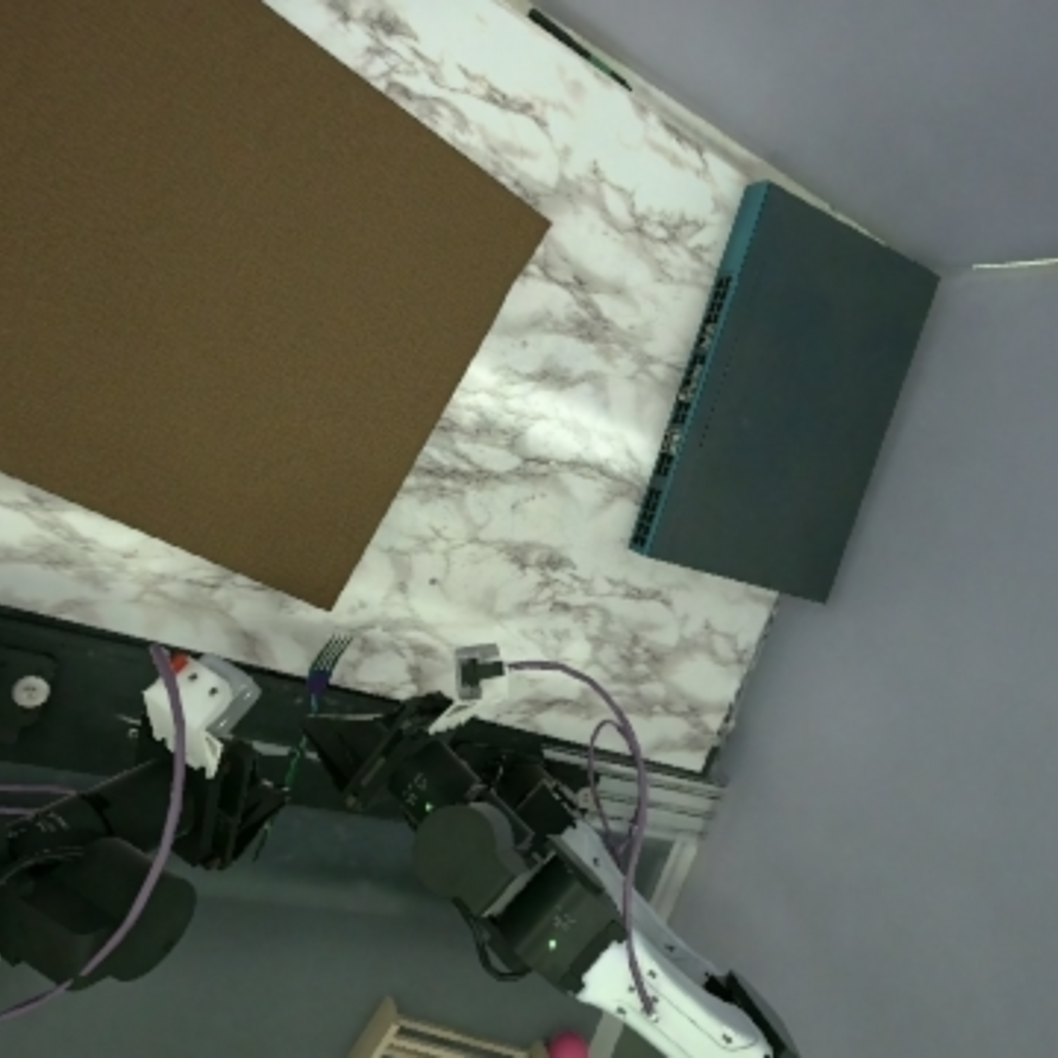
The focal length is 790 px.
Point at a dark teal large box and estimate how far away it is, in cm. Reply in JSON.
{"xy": [812, 286], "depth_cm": 93.4}
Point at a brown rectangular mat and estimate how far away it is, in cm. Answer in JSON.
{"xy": [130, 163], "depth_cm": 68.5}
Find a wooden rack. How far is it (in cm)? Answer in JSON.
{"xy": [371, 1041], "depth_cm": 93.5}
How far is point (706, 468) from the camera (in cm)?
93.0
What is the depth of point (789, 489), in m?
0.983
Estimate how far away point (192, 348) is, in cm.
73.3
